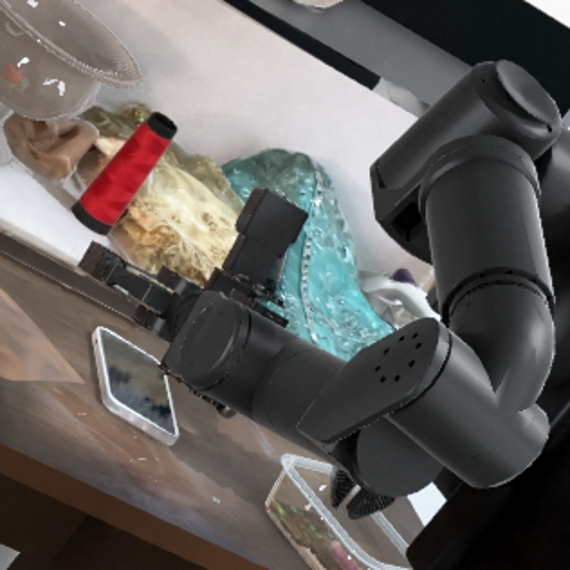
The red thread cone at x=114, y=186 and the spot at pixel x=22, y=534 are 0.6 metres apart.
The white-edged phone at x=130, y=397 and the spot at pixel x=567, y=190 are 0.6 metres apart.
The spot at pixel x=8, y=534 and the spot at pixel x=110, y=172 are 0.6 metres apart.
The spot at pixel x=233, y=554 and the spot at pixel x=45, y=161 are 0.5 metres apart.
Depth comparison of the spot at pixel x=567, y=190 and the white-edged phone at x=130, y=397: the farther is the white-edged phone at x=130, y=397.
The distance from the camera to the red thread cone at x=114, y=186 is 3.5 metres.
